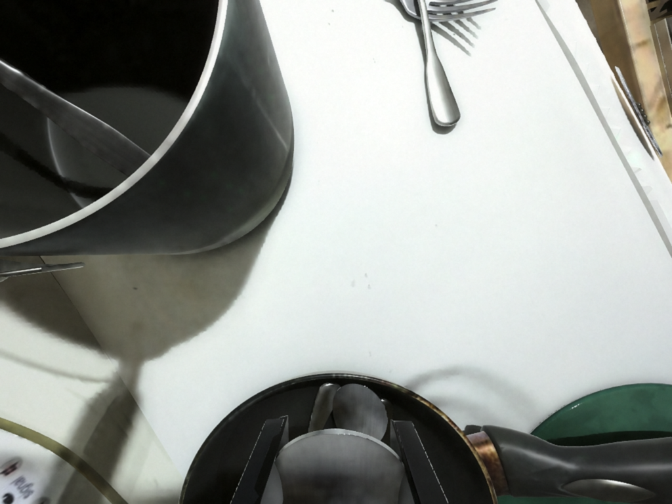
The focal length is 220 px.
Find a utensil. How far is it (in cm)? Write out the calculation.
Pixel: (105, 140)
Opposite edges: (61, 128), (76, 105)
Apparent span = √((76 − 61)² + (128 − 105)²) = 27 px
Real span ≈ 1.4 cm
Depth = focal length × real span ÷ apparent span = 220 × 1.4 ÷ 27 = 11.4 cm
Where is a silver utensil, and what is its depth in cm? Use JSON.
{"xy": [449, 113], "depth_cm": 15.8}
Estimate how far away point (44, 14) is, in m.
0.141
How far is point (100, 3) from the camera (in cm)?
15.0
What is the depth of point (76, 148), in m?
0.161
